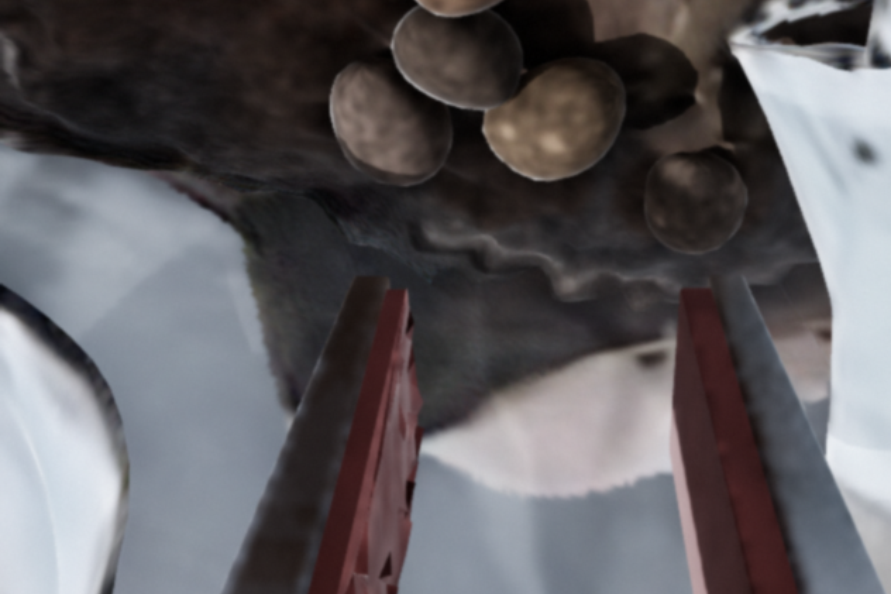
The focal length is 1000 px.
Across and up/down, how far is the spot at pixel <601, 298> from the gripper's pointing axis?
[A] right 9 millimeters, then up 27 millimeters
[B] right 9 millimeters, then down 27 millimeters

[B] right 9 millimeters, then down 27 millimeters

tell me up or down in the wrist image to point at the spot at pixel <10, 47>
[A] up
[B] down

[A] up

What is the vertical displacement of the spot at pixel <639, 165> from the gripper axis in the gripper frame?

Up 5 millimeters.

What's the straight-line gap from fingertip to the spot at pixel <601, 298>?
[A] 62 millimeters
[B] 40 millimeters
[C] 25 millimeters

[A] 62 millimeters

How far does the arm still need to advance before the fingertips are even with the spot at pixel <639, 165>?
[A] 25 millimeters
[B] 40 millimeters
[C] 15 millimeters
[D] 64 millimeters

[B] 40 millimeters

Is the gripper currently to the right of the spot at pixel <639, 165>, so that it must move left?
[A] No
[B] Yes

[A] No

